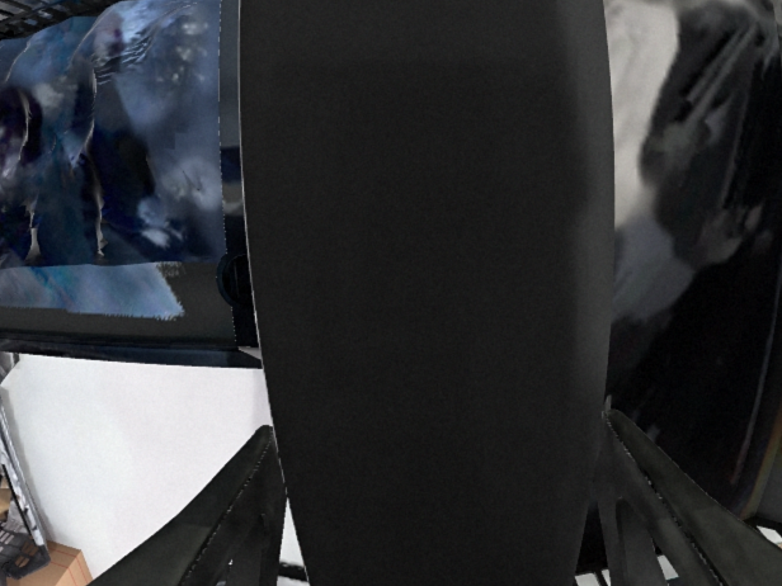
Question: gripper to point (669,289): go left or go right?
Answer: right

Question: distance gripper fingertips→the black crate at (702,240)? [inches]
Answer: 7.4 inches

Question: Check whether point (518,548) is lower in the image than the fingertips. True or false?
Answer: true

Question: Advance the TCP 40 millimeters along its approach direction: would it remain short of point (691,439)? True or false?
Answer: true

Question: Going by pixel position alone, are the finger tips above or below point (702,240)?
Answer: below

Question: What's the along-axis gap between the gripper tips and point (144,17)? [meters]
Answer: 0.291 meters

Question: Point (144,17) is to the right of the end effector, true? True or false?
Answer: false

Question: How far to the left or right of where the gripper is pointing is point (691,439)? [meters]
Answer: right: 0.157 meters

